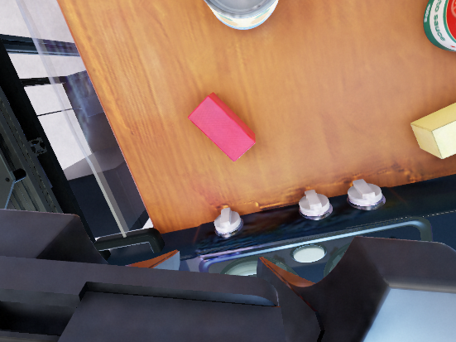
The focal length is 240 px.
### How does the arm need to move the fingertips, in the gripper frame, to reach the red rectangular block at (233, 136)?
The hand-frame displacement from the fingertips to the red rectangular block at (233, 136) is 0.7 centimetres right, 4.0 centimetres up and 9.8 centimetres forward.

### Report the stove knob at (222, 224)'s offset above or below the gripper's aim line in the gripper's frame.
The up/down move of the end effector in its own frame that lines it up with the stove knob at (222, 224) is 5.4 centimetres down.

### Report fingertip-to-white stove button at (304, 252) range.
The gap between the jaw tips and the white stove button at (304, 252) is about 12.0 centimetres.

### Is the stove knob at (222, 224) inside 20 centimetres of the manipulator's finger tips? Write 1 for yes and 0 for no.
1

